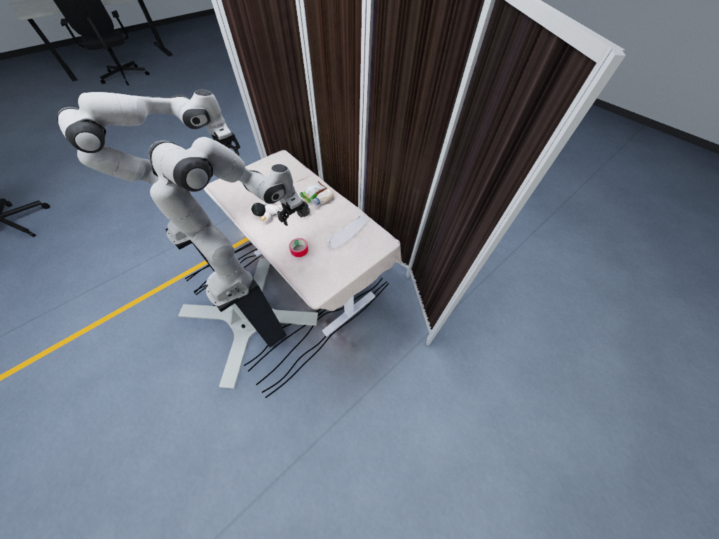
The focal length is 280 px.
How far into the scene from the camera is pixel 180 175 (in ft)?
2.727

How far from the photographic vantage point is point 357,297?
2208mm

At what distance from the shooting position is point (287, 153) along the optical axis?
2.053m

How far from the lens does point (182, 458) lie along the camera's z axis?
1.621m

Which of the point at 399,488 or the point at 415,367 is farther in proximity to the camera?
the point at 415,367

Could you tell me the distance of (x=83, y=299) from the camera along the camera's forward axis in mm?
2172

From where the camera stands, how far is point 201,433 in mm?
1692

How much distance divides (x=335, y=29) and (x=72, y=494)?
2.822 meters

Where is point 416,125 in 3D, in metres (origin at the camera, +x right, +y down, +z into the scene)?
(0.282, -0.719, 1.400)

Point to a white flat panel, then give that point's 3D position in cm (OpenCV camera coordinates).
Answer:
[352,229], at (-4.3, -23.0, 162.8)

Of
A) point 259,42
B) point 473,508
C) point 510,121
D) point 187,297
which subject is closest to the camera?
point 510,121

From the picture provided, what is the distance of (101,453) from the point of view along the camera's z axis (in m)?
1.630

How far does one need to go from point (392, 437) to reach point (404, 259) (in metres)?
1.220

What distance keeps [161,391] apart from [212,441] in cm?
49.6

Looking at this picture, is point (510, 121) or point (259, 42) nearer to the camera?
point (510, 121)

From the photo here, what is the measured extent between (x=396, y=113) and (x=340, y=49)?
44.6 cm

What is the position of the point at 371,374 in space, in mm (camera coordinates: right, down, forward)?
(83, 709, 1895)

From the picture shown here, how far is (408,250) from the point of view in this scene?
2.104 metres
